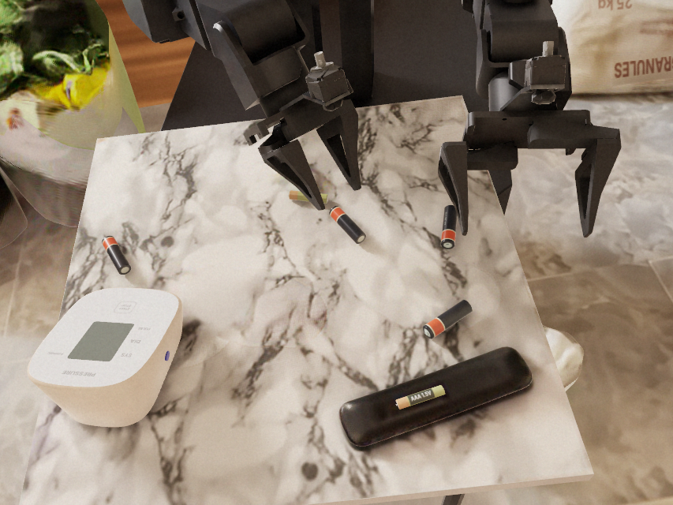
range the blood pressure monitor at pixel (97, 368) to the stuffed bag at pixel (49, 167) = 78.3 centimeters
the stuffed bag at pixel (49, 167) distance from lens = 113.3 centimeters
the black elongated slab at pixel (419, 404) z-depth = 51.1 centimeters
